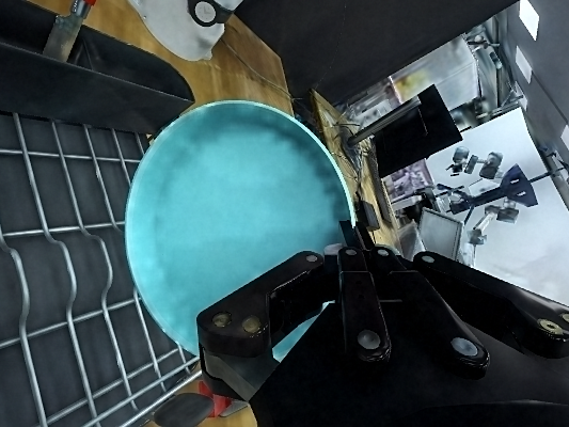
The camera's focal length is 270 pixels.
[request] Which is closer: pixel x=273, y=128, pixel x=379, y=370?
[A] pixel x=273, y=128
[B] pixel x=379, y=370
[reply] B
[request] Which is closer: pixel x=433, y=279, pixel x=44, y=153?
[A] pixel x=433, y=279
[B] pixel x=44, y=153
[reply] A
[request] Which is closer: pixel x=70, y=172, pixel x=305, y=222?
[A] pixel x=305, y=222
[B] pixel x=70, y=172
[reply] A
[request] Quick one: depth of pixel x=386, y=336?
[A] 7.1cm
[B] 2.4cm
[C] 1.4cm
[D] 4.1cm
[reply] A
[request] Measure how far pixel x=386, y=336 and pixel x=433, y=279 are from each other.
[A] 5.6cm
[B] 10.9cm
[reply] A
